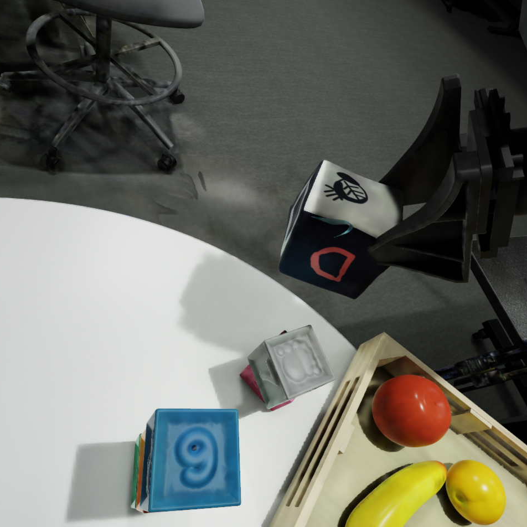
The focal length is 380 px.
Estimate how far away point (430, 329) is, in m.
1.552
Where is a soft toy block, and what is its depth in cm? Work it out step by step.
Location: (340, 263)
Opposite edges: (321, 287), (362, 176)
Size in pixels = √((362 - 321)² + (287 - 176)²) = 118 px
Real size ≈ 10.1 cm
Distance from the camera = focal length · real size / size in pixels = 380 · 10.1 / 118 = 32.5 cm
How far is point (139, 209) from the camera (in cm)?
138.0
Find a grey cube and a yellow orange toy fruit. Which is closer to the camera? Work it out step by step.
Grey cube: pixel (292, 368), depth ≈ 34.0 cm
Yellow orange toy fruit: pixel (468, 483), depth ≈ 40.5 cm
Compare the depths: 34.0 < 40.5
Closer: grey cube
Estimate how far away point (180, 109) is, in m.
1.719
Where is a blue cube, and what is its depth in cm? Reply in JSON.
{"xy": [174, 449], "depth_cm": 23.1}
